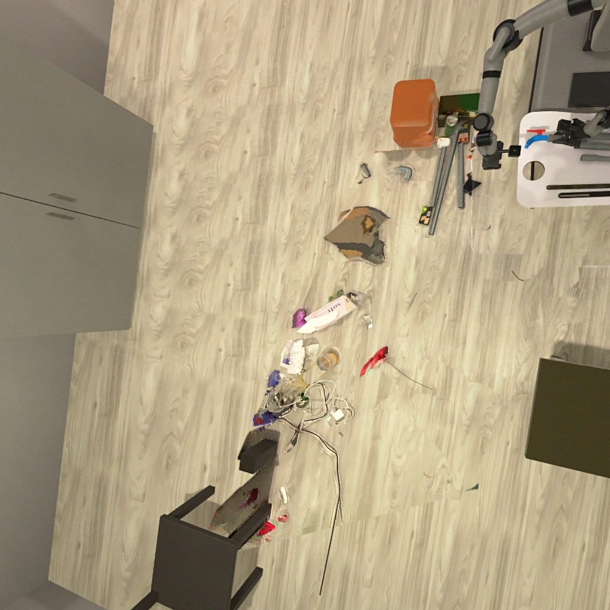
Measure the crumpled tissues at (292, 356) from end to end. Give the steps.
True size: about 18.8 cm
Opposite edges: (290, 373), (294, 341)
Apparent size = sqrt((294 - 290)^2 + (373 - 341)^2) = 32 px
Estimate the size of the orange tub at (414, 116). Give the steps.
True size: about 33.6 cm
Opposite edges: (414, 79), (414, 147)
Apparent size = 147 - 79 = 68 px
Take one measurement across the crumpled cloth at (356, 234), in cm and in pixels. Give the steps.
True size: about 29.6 cm
Opposite edges: (352, 257), (363, 206)
Apparent size = sqrt((363 - 352)^2 + (257 - 206)^2) = 52 px
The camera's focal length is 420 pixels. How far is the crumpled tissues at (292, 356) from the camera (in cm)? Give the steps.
Distance = focal length * true size / apparent size = 420 * 18.8 / 32 = 246.8 cm
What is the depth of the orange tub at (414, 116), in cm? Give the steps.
Distance = focal length * true size / apparent size = 420 * 33.6 / 68 = 207.5 cm
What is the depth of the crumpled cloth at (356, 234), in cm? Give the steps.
Distance = focal length * true size / apparent size = 420 * 29.6 / 52 = 239.1 cm
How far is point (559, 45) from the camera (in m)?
1.86
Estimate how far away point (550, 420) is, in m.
1.78
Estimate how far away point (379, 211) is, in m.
2.33
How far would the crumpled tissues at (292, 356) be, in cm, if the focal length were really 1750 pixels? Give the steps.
Distance = focal length * true size / apparent size = 1750 * 18.8 / 32 = 1028.1 cm
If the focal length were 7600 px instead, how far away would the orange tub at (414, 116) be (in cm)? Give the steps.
Distance = focal length * true size / apparent size = 7600 * 33.6 / 68 = 3755.3 cm
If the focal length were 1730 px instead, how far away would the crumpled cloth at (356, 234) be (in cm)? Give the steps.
Distance = focal length * true size / apparent size = 1730 * 29.6 / 52 = 984.8 cm
